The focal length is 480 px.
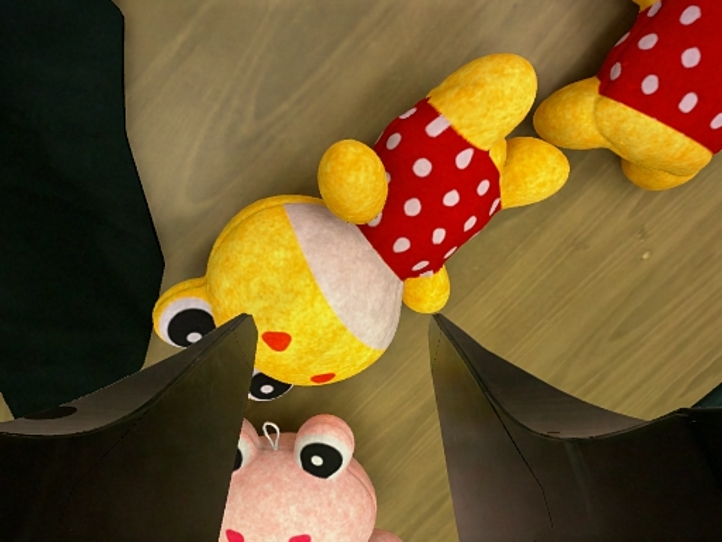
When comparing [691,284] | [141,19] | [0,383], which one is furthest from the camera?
[691,284]

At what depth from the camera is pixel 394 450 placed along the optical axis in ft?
1.185

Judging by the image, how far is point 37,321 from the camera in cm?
26.7

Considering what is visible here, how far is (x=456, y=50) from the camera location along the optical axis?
25.5 cm

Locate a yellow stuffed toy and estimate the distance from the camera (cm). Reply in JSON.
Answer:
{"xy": [326, 281], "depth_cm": 21.0}

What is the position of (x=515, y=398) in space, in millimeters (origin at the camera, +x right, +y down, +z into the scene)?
(26, 22, 82)

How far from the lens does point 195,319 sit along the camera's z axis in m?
0.228

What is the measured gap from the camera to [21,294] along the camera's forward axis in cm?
26.2

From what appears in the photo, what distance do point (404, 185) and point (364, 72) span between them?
7.5 cm

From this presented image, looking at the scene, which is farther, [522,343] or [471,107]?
[522,343]

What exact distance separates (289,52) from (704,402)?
410 mm

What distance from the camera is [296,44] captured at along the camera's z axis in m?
0.243

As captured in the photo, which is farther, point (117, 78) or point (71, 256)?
point (71, 256)

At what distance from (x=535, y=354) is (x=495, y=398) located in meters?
0.283

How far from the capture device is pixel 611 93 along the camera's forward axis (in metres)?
0.232

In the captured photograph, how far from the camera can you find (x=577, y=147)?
258 mm

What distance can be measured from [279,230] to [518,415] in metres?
0.155

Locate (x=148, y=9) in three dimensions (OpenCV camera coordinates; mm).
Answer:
(-100, -123, 228)
